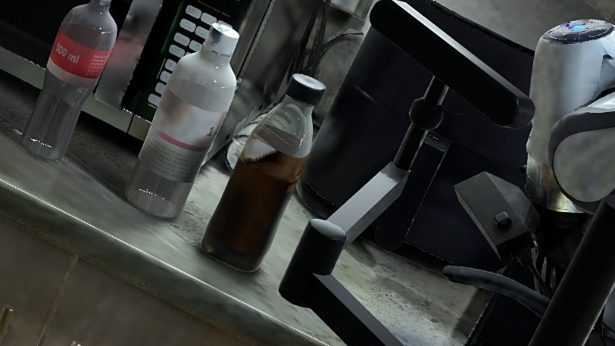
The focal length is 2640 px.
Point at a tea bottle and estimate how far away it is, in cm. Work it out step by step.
Pixel: (249, 226)
Edge pixels: (233, 168), (291, 195)
Span in pixels = sqrt((291 - 233)^2 + (195 - 168)^2) = 64 px
Real span: about 6.7 cm
Depth = focal length * real span / span in pixels = 2640 * 6.7 / 64 = 276.4 cm
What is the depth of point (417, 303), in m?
2.92
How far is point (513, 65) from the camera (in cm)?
290.9
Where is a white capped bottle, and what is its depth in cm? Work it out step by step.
Pixel: (179, 111)
Edge pixels: (153, 117), (212, 144)
Span in pixels = sqrt((212 - 153)^2 + (144 - 117)^2) = 65 px
Real span: about 6.8 cm
Depth = focal length * real span / span in pixels = 2640 * 6.8 / 65 = 276.2 cm
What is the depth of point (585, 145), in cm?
239.3
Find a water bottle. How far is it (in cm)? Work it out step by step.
Pixel: (95, 31)
Edge pixels: (45, 69), (93, 88)
Span in pixels = sqrt((93 - 45)^2 + (88 - 69)^2) = 52 px
Real span: about 5.5 cm
Depth = focal length * real span / span in pixels = 2640 * 5.5 / 52 = 279.2 cm
